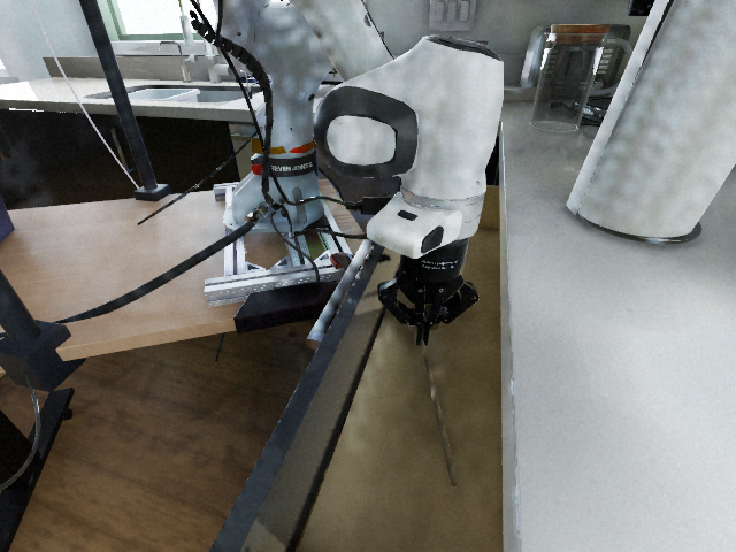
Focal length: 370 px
camera-to-paper towel holder at (671, 239) distance - 459 millimeters
depth reading for point (45, 478) - 1073 millimeters
the wooden stick at (436, 406) z distance from camera - 411 millimeters
nearer to lens (the glass pitcher at (561, 73) / point (713, 77)) - point (713, 77)
distance from camera to point (36, 132) - 1474 millimeters
point (483, 263) depth - 739 millimeters
